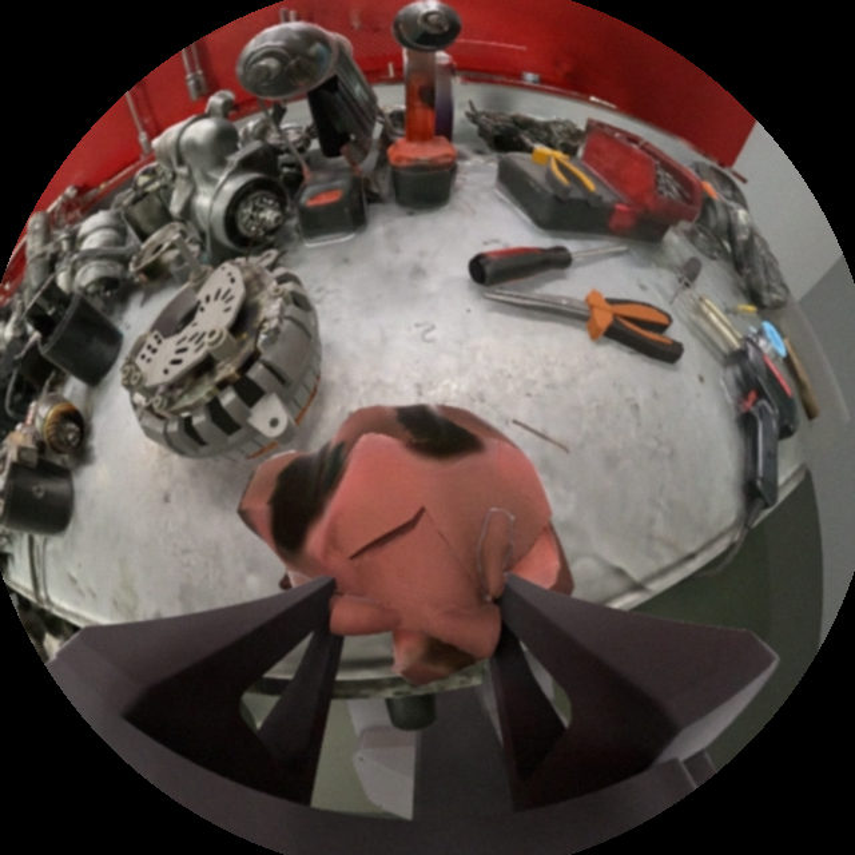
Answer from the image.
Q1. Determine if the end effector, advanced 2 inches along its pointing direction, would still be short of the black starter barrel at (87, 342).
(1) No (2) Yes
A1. (2)

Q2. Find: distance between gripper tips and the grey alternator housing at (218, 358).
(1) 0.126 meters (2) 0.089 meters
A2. (1)

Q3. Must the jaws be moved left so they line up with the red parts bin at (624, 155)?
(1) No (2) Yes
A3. (1)

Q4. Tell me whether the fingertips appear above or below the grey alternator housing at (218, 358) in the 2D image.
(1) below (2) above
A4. (1)

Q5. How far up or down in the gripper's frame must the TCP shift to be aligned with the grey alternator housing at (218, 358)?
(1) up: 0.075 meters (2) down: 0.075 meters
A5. (1)

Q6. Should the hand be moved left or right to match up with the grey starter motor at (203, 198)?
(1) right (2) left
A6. (2)

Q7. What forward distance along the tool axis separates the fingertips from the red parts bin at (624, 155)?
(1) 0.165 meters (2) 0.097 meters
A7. (1)

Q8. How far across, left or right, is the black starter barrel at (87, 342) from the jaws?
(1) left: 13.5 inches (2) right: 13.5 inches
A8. (1)

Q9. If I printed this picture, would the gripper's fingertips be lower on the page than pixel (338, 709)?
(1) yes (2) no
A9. (2)

